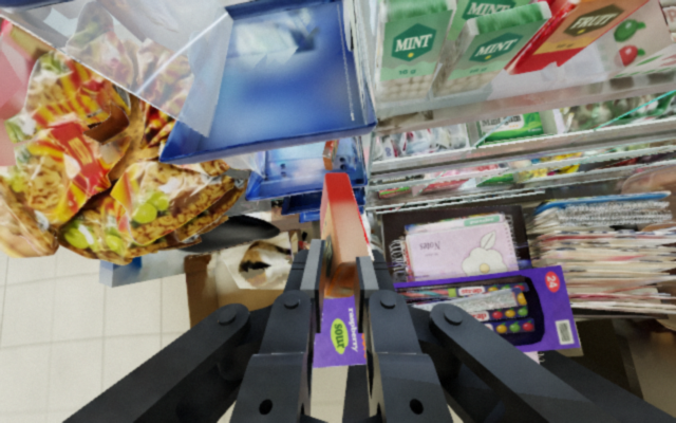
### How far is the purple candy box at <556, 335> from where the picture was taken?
about 15.6 inches

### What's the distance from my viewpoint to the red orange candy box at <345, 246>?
about 4.0 inches

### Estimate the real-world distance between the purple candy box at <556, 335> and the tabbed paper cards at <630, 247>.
about 8.7 inches

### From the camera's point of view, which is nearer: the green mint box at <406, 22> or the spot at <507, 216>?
the green mint box at <406, 22>

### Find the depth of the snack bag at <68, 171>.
about 12.4 inches

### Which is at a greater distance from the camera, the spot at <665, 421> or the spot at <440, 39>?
the spot at <665, 421>

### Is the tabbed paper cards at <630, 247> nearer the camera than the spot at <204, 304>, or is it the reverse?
the tabbed paper cards at <630, 247>

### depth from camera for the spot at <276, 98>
about 8.6 inches

